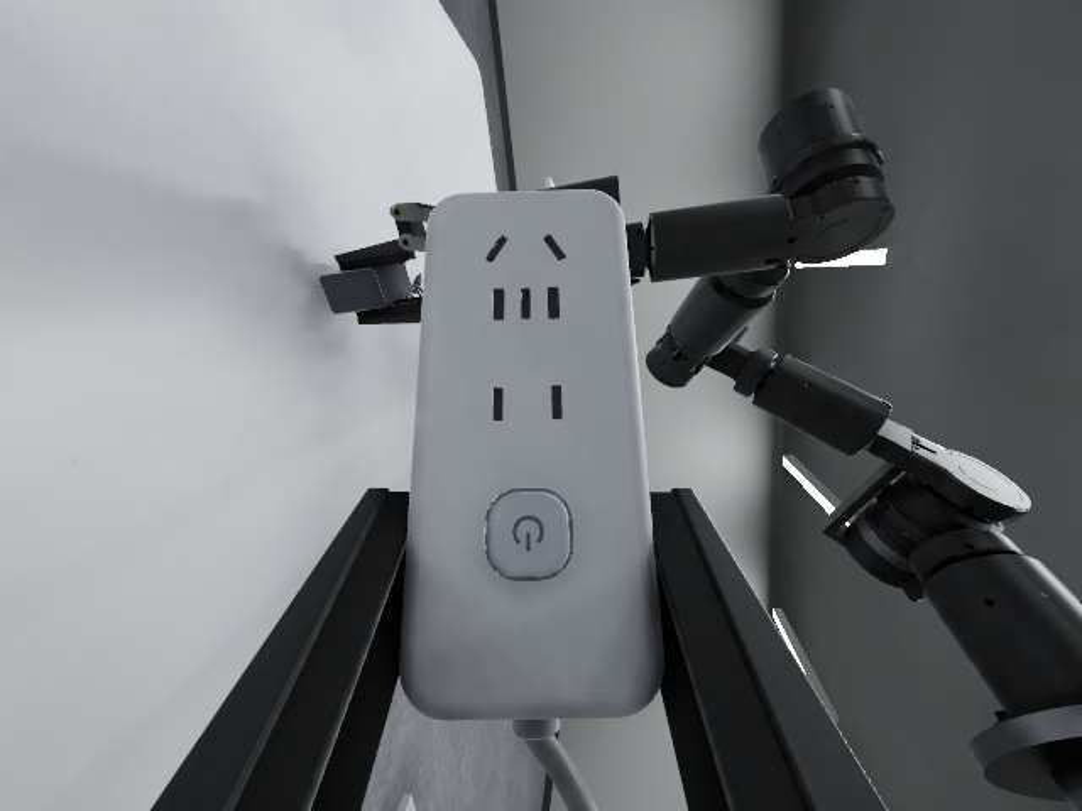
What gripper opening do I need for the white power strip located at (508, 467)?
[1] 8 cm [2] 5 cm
2
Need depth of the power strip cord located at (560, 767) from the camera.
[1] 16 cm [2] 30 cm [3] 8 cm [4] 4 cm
3
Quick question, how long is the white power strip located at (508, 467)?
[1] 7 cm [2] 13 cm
2
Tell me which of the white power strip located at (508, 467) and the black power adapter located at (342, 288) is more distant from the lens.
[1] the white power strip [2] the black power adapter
2
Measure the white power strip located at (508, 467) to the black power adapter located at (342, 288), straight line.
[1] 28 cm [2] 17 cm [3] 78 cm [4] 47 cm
1
